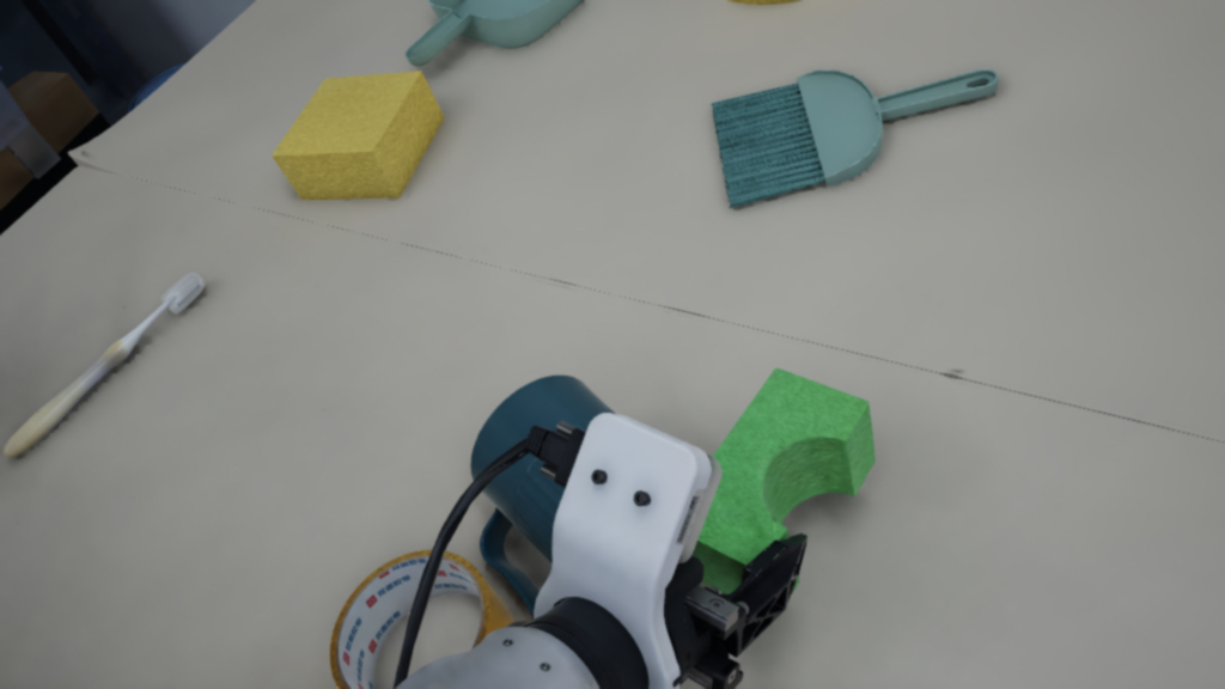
the yellow block at [345, 129] - width: 12.7 centimeters.
measured depth of the small teal brush at [754, 139]: 73.0 centimeters.
straight-line distance the small teal brush at [754, 139] to the yellow block at [345, 129]: 32.8 centimeters.
depth to the toothbrush at [116, 351]: 76.9 centimeters.
